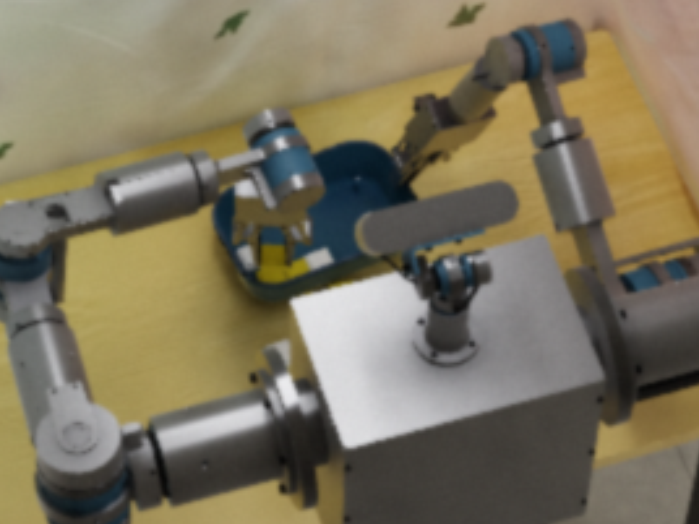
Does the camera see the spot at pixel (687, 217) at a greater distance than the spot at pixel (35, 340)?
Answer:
yes
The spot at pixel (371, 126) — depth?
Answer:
~3.92 m
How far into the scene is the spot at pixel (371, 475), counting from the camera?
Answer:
~3.02 m
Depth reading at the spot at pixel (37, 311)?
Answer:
~3.20 m
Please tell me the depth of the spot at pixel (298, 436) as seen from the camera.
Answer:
~2.99 m
